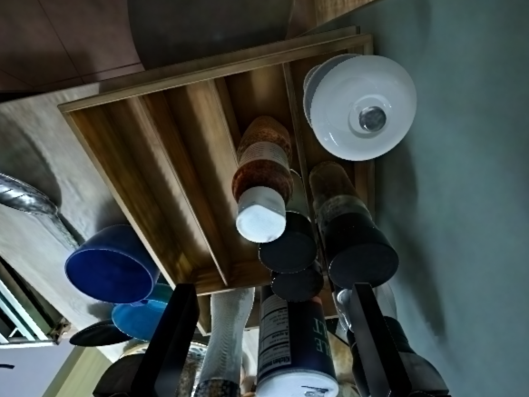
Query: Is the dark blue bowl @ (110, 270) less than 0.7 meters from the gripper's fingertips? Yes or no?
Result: Yes.
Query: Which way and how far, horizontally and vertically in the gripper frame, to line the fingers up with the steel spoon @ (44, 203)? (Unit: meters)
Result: Go 0.300 meters to the left and 0.068 meters down.
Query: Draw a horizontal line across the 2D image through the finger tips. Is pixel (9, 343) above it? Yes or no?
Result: No.
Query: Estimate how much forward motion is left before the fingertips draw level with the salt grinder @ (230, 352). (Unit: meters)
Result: 0.071 meters.
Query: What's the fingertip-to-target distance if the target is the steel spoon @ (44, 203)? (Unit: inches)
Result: I estimate 13.9 inches.
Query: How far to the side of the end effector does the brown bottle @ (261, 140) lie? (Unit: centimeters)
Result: 1.1 centimeters to the left, roughly.
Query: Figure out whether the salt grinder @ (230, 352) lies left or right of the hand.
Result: That's left.
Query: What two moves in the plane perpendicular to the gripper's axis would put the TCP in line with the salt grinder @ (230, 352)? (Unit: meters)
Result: The alignment correction needed for the salt grinder @ (230, 352) in the gripper's frame is 0.053 meters to the left and 0.206 meters down.
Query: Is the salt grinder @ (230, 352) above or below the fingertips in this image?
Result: In the image, the salt grinder @ (230, 352) is below the fingertips.
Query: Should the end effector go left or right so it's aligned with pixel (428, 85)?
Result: Hmm, right.
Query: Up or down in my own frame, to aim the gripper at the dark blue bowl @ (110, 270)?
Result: It's down.
